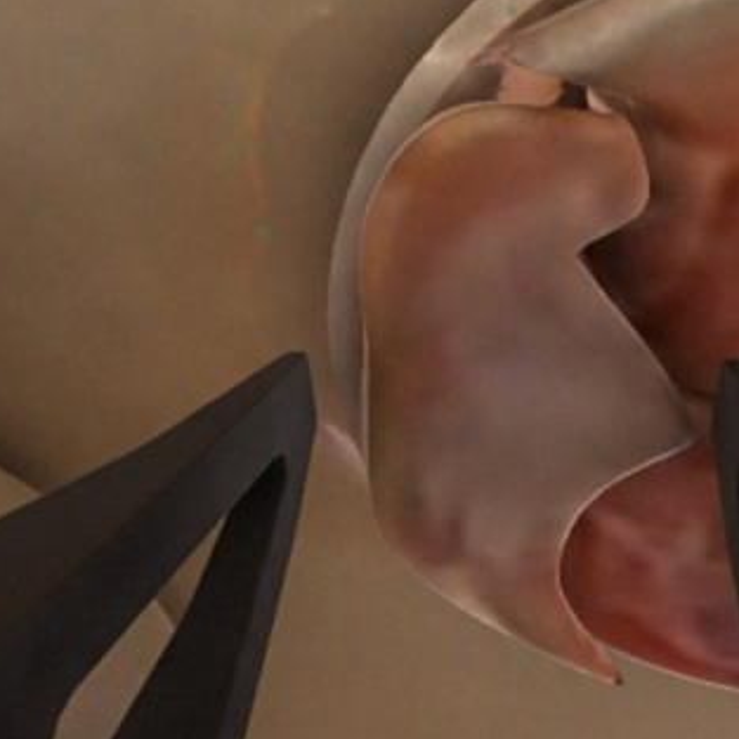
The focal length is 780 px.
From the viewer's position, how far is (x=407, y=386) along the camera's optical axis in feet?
0.388

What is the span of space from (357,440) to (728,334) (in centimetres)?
6.7

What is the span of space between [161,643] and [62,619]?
0.421ft

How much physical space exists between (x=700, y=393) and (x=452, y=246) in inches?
1.98

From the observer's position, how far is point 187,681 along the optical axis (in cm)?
10.4

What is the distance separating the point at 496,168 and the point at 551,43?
1.8 centimetres

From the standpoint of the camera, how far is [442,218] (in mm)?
103

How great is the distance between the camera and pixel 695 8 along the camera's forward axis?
8.6 cm

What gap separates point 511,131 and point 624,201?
0.018m

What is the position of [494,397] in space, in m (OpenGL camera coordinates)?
(0.019, -0.004, -0.115)

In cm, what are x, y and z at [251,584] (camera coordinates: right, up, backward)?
(-1.3, -2.5, -10.8)

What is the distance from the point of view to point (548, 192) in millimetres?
98

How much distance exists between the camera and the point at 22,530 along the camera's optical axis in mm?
75

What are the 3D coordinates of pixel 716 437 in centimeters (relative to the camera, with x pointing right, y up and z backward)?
(5.1, -1.0, -11.2)

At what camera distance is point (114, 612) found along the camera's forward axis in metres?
0.075

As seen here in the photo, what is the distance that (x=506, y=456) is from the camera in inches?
4.74

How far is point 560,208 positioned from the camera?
9.8cm

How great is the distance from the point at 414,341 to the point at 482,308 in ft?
0.038
